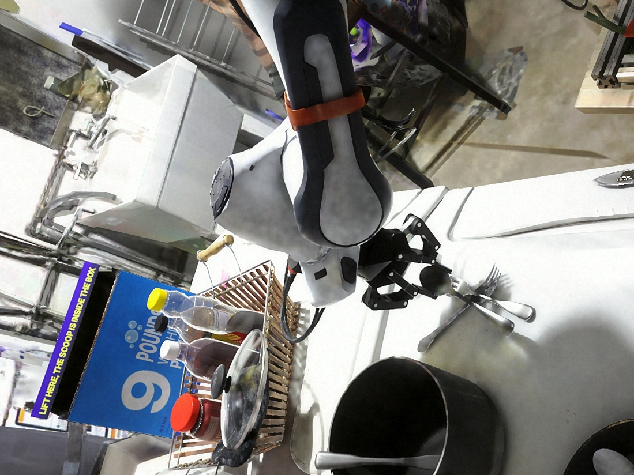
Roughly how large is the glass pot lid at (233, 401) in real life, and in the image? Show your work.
Real size ≈ 17.4 cm
Endpoints: (225, 446), (247, 334)
Apparent size = √((247 − 225)² + (446 − 334)²) = 114 px
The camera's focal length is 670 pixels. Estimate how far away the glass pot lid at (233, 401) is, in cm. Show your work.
Distance = focal length × real size / apparent size = 670 × 17.4 / 114 = 102.3 cm
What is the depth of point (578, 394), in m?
0.745
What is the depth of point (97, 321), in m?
1.386
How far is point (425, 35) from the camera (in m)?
2.381
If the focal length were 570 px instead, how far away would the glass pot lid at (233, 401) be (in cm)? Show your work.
Distance = focal length × real size / apparent size = 570 × 17.4 / 114 = 87.0 cm
